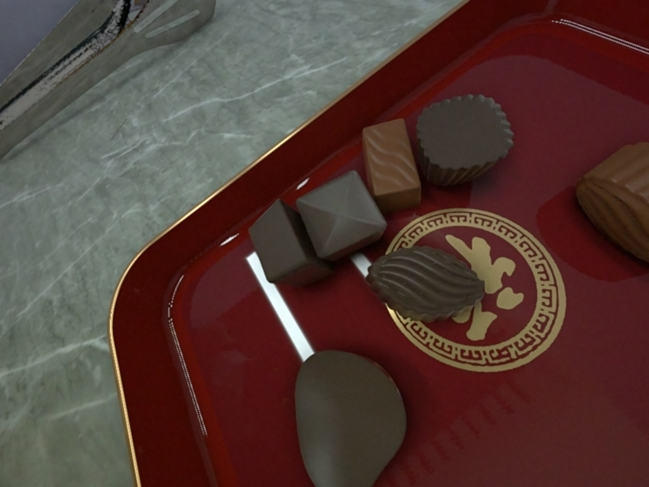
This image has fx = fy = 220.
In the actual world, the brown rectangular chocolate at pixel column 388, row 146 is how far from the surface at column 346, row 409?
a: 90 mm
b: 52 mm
a
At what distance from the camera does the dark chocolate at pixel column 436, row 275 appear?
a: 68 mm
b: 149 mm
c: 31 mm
a
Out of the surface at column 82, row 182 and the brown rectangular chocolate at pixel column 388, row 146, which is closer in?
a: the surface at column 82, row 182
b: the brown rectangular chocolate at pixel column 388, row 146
b
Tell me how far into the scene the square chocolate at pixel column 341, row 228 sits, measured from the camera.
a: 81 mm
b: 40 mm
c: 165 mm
a
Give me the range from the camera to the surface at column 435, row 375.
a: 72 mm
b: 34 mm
a
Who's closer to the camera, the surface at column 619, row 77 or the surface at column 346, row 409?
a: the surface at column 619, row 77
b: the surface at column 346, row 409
b
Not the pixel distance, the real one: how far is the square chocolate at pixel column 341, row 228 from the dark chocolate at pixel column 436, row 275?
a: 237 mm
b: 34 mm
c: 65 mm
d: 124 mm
b
